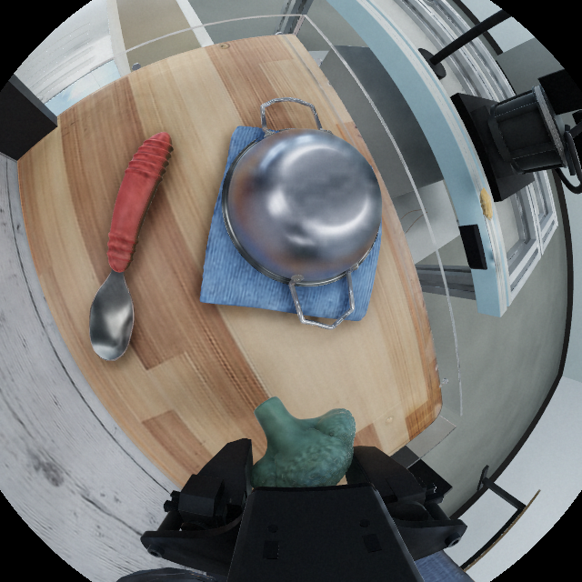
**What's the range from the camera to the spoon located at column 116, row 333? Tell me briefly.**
Roughly 11.6 centimeters from the viewpoint.

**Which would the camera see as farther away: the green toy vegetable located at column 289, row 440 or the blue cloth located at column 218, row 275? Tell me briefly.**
Looks like the blue cloth.

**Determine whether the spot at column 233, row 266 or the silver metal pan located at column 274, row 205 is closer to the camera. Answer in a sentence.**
The silver metal pan located at column 274, row 205 is nearer.

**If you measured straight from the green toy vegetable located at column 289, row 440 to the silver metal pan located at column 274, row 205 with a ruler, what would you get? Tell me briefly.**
Around 10.1 centimeters.

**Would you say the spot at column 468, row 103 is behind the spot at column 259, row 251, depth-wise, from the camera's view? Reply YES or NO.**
YES

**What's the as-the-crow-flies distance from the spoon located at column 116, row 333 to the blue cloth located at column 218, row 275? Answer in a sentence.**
That's roughly 7.3 centimeters.

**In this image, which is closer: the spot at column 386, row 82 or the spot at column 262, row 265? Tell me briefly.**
Looks like the spot at column 262, row 265.

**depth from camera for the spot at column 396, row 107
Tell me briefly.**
Looks like 35.0 centimeters.

